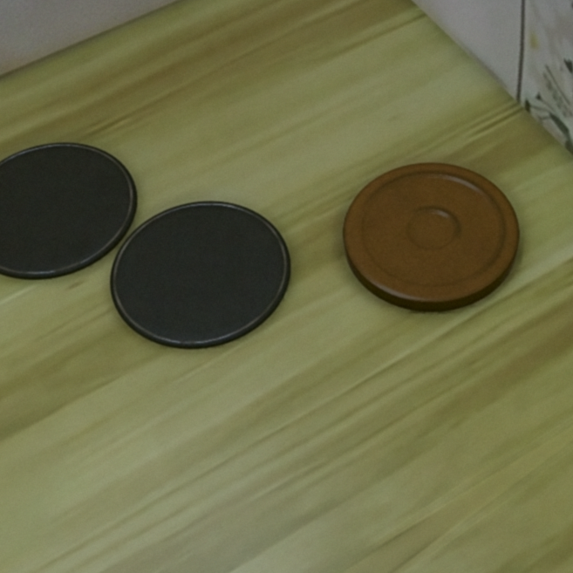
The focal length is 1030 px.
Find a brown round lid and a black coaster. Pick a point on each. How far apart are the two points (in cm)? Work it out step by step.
Brown round lid: pixel (426, 252), depth ≈ 63.9 cm
Black coaster: pixel (90, 201), depth ≈ 66.5 cm
Gap in the image plane ≈ 22.1 cm
Depth gap = 66.5 − 63.9 = 2.6 cm
Distance = √(gap in the image plane² + depth gap²) = √(22.1² + 2.6²) = 22.3 cm
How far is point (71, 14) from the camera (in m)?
0.731
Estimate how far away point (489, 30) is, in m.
0.698
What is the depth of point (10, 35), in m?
0.713
